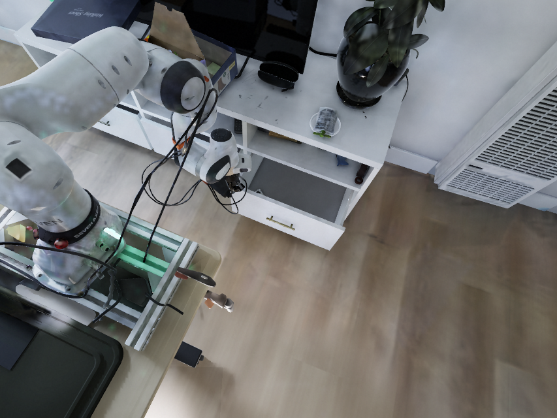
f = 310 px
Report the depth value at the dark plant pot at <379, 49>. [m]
Roughly 0.914 m
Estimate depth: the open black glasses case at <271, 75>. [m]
Roughly 1.191 m
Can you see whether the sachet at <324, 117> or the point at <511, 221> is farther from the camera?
The point at <511, 221>
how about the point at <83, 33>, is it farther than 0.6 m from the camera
Yes
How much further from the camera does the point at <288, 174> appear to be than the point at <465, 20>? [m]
Roughly 0.505 m
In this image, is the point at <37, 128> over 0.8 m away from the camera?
No
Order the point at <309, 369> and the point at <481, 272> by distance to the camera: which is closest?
The point at <309, 369>
